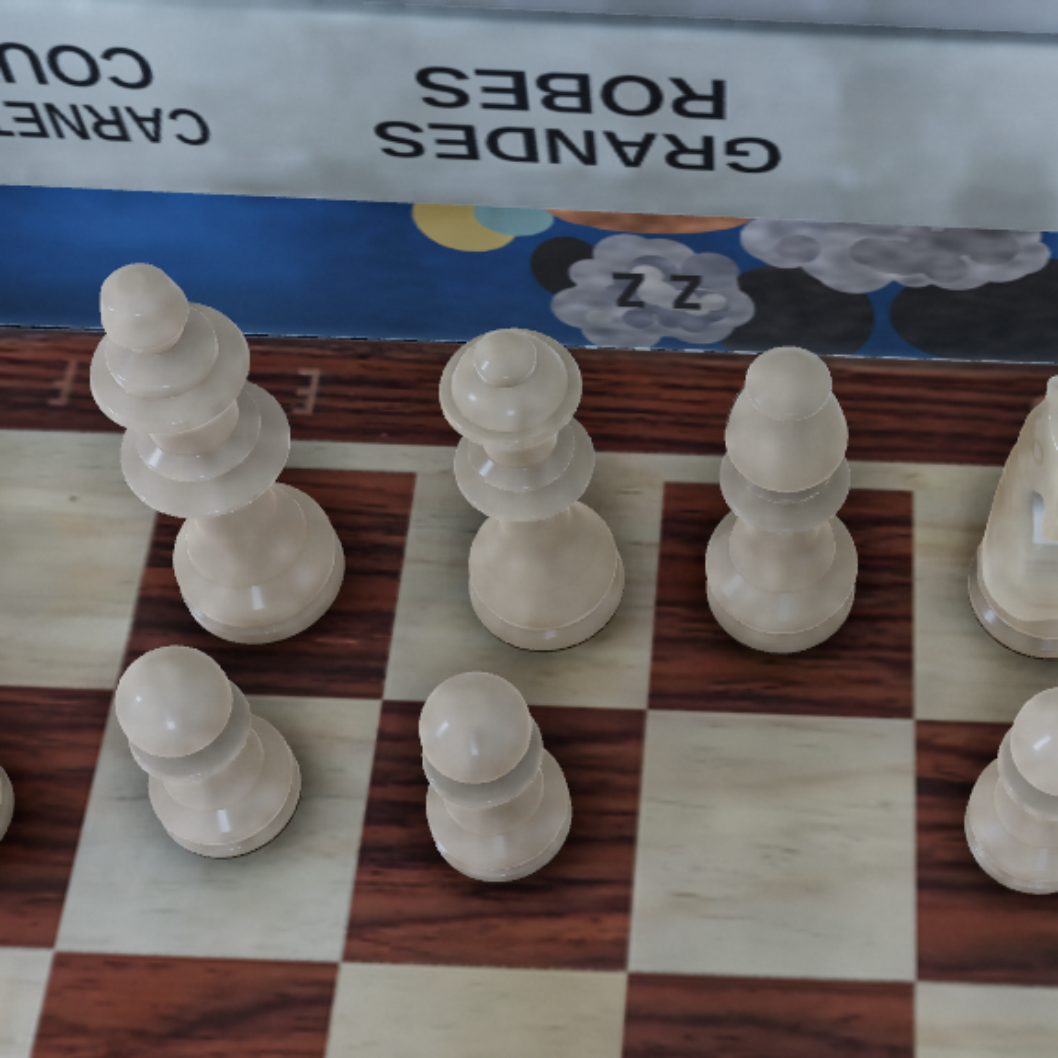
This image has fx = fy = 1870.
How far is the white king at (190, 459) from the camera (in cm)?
18.8
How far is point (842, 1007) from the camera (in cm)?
19.6
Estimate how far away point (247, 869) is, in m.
0.202
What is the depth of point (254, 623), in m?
0.212
